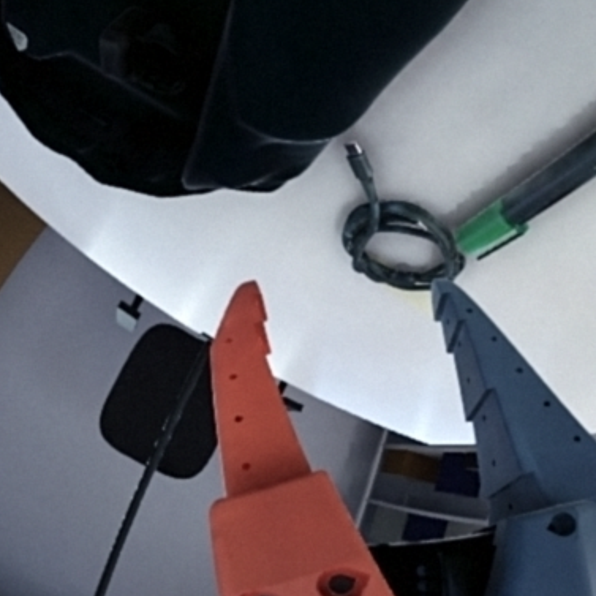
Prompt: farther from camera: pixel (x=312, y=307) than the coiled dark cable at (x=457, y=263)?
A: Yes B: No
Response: A

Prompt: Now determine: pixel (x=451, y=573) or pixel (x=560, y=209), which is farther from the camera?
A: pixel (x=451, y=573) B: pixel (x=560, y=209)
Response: B

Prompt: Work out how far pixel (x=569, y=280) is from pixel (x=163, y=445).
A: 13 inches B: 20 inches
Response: B

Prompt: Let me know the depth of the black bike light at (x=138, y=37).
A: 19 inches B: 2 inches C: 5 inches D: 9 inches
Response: C

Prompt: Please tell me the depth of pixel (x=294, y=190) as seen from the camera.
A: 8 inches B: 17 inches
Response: A

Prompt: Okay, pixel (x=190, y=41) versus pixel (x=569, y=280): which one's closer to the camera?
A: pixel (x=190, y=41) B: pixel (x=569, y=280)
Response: A

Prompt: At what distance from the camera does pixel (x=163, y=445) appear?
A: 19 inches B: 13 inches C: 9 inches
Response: A

